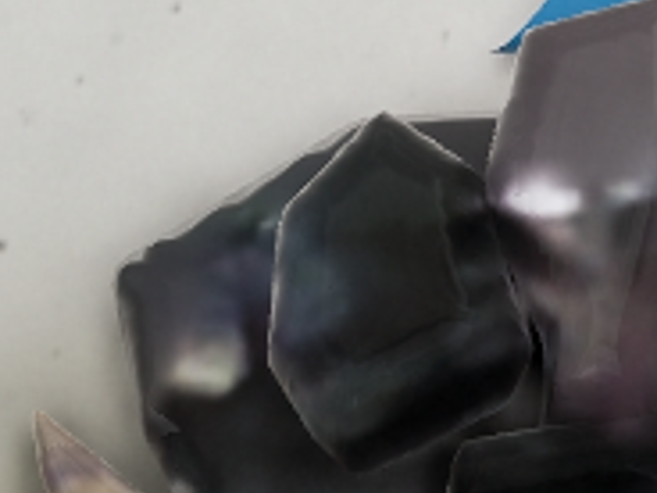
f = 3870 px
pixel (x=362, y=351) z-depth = 92.8 cm
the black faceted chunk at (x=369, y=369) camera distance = 92.6 cm
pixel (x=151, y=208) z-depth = 102.9 cm
